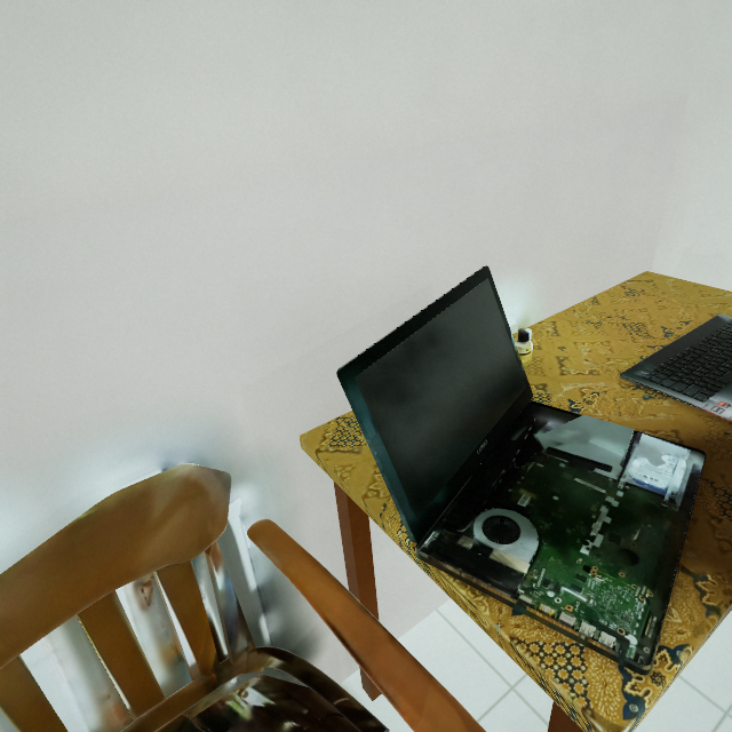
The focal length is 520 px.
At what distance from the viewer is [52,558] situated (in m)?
0.56

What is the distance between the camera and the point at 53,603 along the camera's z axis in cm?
59.2

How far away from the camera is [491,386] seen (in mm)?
769

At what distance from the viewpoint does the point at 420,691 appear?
0.58 m

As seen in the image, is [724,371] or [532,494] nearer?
[532,494]

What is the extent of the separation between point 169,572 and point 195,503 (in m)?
0.13

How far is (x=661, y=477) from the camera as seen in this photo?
68.5 cm

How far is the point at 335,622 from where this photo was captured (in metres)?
0.62

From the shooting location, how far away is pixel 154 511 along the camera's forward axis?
0.64 m

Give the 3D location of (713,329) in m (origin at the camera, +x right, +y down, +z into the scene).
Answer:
(0.691, -0.072, 1.032)

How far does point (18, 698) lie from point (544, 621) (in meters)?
0.64

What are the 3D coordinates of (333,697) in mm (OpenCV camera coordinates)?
(-49, 500, 784)

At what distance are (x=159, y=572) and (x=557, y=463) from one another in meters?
0.57

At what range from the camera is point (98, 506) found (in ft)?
1.90

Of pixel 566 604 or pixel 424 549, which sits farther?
pixel 424 549

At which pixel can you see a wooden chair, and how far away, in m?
[167,502], 0.644 m

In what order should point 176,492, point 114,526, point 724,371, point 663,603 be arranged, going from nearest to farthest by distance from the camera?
1. point 663,603
2. point 114,526
3. point 176,492
4. point 724,371

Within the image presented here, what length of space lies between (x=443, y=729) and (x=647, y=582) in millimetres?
269
